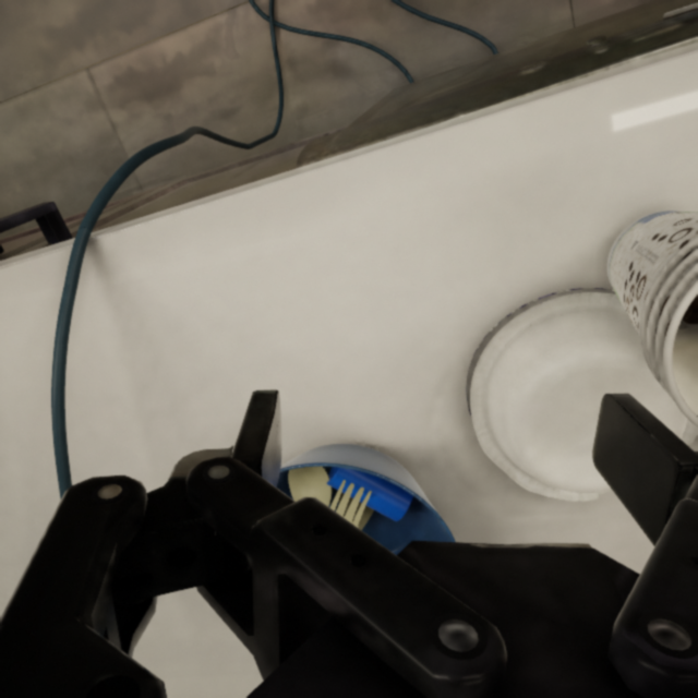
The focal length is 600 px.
Homework: given the wrist camera view, must the robot's hand move up or down to point directly at the fork at pixel (357, 498)?
A. down B. up
A. down
Say the move that gets the fingers lined up with the point at (534, 491).
A. right by 11.2 cm and down by 16.3 cm B. left by 11.2 cm and up by 16.3 cm C. right by 11.2 cm and up by 16.3 cm D. left by 11.2 cm and down by 16.3 cm
A. right by 11.2 cm and down by 16.3 cm
The distance from the gripper fingertips to the point at (636, 390) is what?
A. 32.5 cm B. 22.9 cm
B. 22.9 cm
Find how much the point at (382, 510) is above or below the end effector axis, per the wrist camera.
A. up by 18.9 cm B. down by 18.9 cm
B. down by 18.9 cm
What is the projected distance from the fingertips to the point at (382, 510) along the approach direction?
A. 21.4 cm B. 7.2 cm C. 4.2 cm D. 12.4 cm
A. 21.4 cm
How far do I shift left or right to line up with the fork at pixel (357, 498)? Answer in cm.
Left by 1.3 cm
